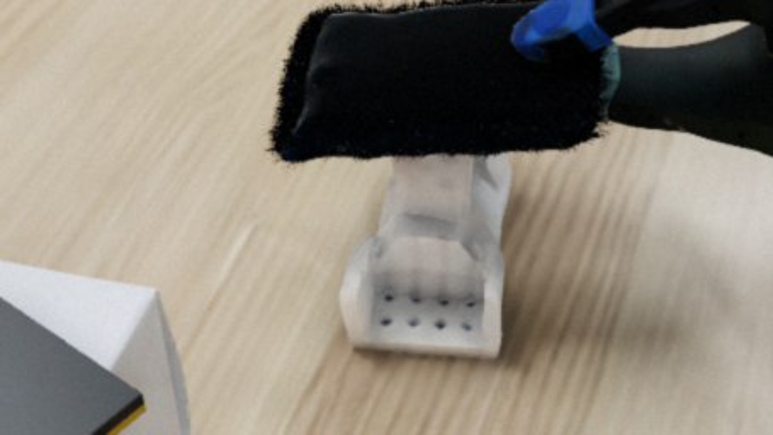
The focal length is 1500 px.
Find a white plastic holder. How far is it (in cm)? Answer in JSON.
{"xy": [440, 233], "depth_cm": 44.4}
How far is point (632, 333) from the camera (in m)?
0.45
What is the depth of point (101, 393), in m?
0.32
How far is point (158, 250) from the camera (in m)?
0.48
